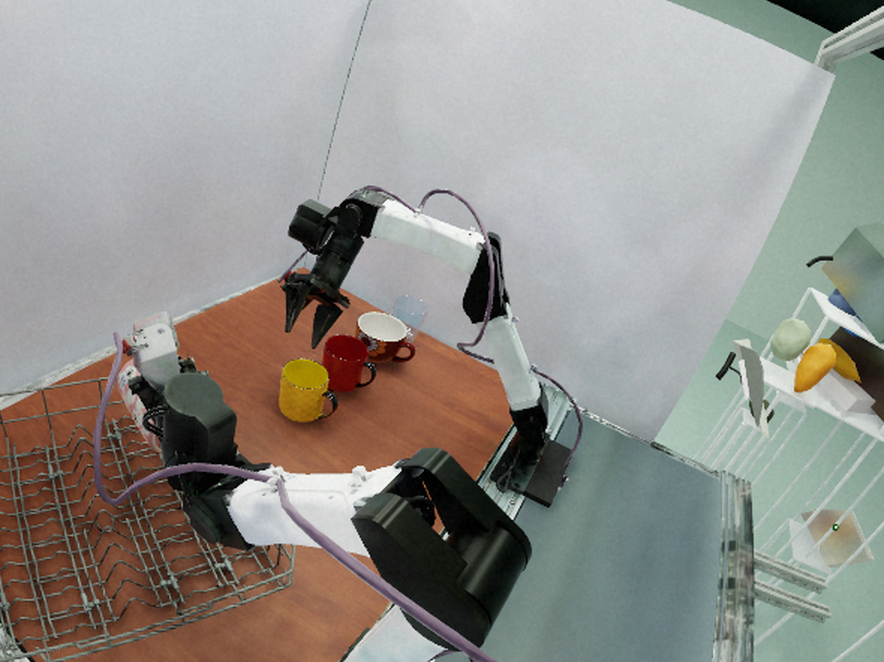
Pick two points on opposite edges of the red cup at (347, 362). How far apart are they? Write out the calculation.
Actual size ≈ 11.6 cm
Opposite edges: (340, 334), (355, 389)
Size in the image = √((355 - 340)² + (389 - 334)²) = 57 px
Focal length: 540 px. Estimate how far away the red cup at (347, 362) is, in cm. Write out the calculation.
Distance from the camera = focal length · actual size / size in the image = 540 · 11.6 / 57 = 109.9 cm
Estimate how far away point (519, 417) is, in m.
0.964
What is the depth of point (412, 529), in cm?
31.3
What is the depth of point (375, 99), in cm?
126.3
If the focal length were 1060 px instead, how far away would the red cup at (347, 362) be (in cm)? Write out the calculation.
Distance from the camera = focal length · actual size / size in the image = 1060 · 11.6 / 57 = 215.7 cm
